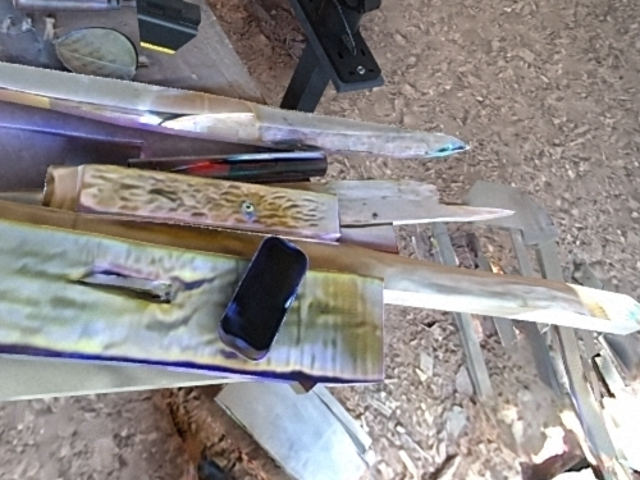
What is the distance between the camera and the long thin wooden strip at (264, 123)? Estimated at 78.5 cm.
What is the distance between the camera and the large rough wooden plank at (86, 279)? Estimated at 54.1 cm.
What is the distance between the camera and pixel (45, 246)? Estimated at 53.8 cm.
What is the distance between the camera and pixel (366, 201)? Estimated at 74.9 cm.
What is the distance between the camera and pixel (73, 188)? Estimated at 62.6 cm.
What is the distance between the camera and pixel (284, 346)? Estimated at 57.0 cm.
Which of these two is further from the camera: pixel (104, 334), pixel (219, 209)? Pixel (219, 209) is further.
